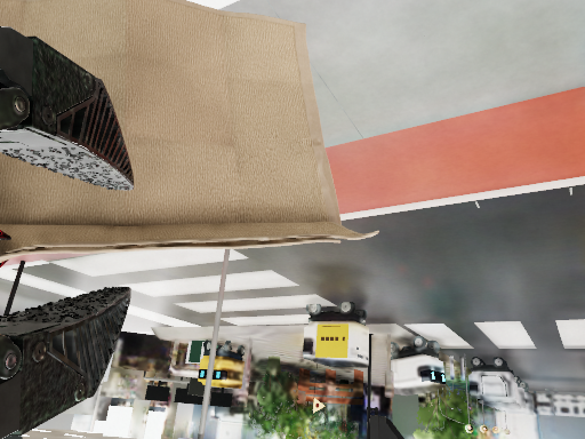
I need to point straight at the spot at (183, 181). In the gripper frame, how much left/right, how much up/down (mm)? Left by 47 mm / up by 57 mm
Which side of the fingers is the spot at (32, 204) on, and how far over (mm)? Left by 158 mm
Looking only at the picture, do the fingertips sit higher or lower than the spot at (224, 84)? Lower
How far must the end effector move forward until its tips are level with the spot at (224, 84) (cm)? 27.6 cm
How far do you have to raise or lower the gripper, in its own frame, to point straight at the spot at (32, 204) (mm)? Up by 33 mm
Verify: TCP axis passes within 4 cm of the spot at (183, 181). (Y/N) N
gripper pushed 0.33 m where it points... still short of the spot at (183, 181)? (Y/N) N
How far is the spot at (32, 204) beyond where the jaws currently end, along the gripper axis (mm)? 169 mm
